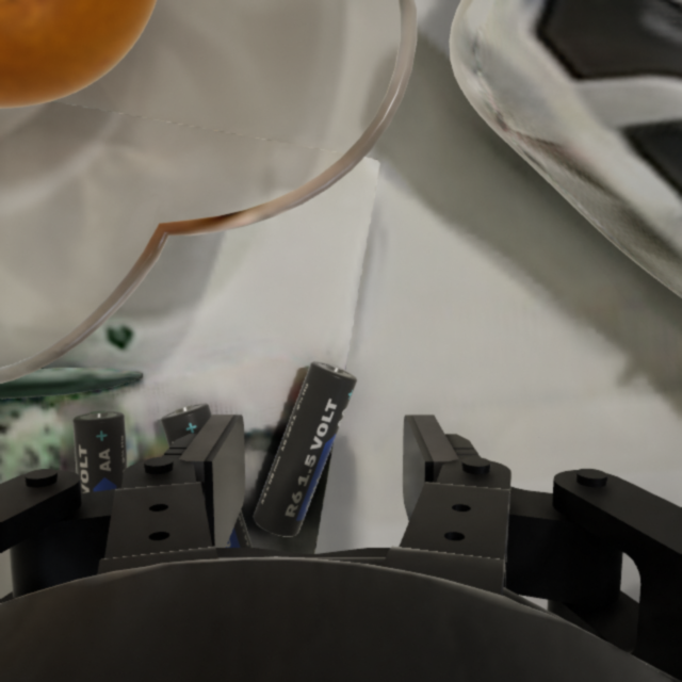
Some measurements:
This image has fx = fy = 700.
How far must the fingertips go to be at the green pen at pixel (96,379)?
[a] 7.7cm
[b] 3.7cm
a
For this image, determine the depth of the point at (64,367).
[a] 43.8cm
[b] 9.8cm
[c] 20.7cm
[d] 92.8cm
c
Which way, and how far, should the hand shift sideways to be centered on the point at (603,196)?
[a] left: 6.7cm
[b] right: 6.7cm
b
Can you tell me the distance from the gripper's fingers to the point at (345,368)?
[a] 9.1cm
[b] 2.4cm
[c] 1.2cm
[d] 4.7cm
d
What's the remaining forward stroke to the point at (603,196)?
1.4cm
